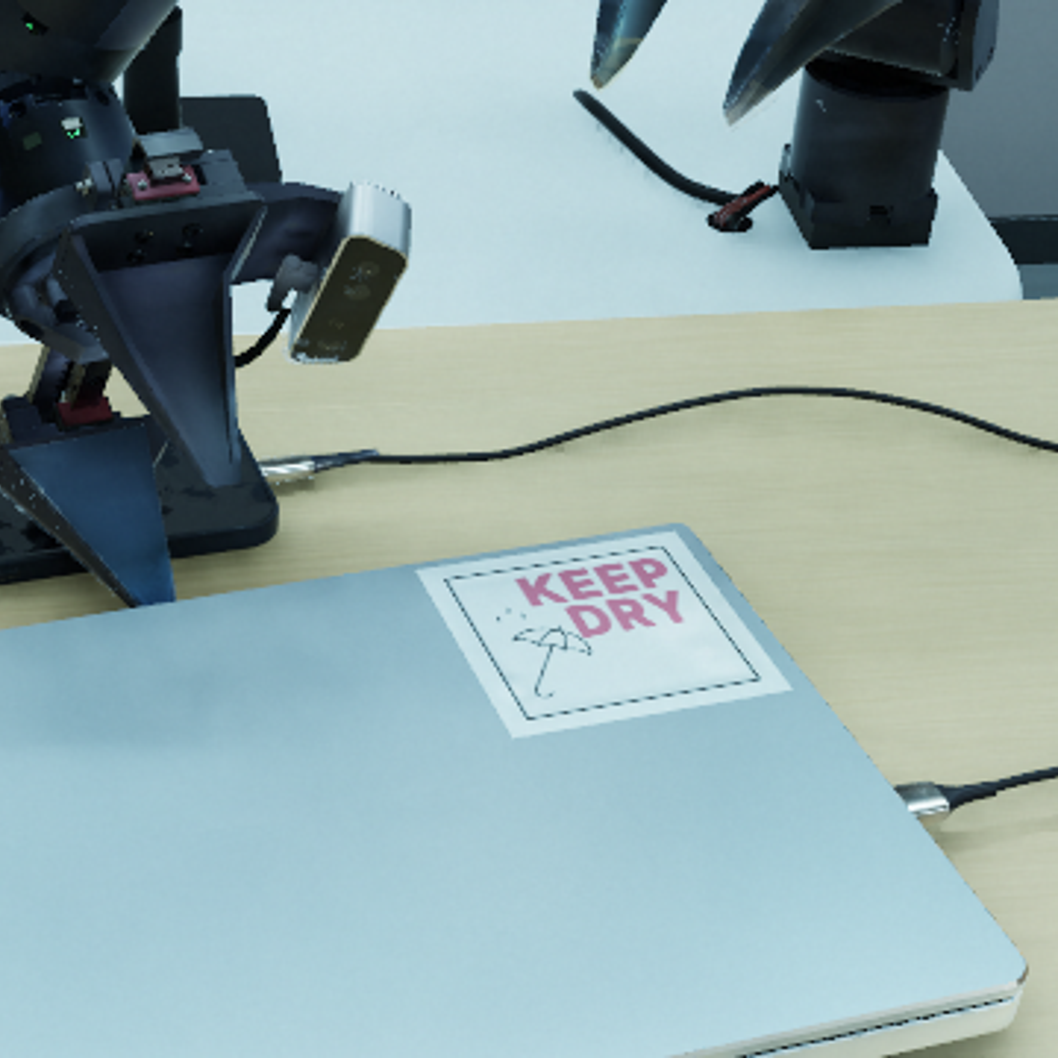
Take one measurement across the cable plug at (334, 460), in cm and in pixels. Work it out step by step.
Real size: about 4.3 cm
Edges: (261, 471), (378, 454)
Size in the image = sqrt((378 - 261)^2 + (471 - 454)^2) = 118 px
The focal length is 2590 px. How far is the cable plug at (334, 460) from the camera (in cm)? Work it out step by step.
Depth = focal length * real size / size in the image = 2590 * 4.3 / 118 = 94.4 cm
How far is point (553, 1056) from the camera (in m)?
0.651
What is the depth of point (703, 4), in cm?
128.1
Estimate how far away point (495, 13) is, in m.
1.266
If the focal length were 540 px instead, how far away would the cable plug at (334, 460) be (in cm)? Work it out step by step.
Depth = focal length * real size / size in the image = 540 * 4.3 / 118 = 19.7 cm
